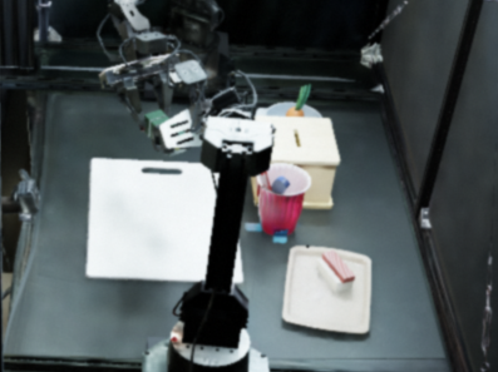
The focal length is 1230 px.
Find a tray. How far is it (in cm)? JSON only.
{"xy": [319, 303], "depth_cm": 216.4}
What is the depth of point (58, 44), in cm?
277.3
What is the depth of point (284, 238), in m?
2.30
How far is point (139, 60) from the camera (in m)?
2.22
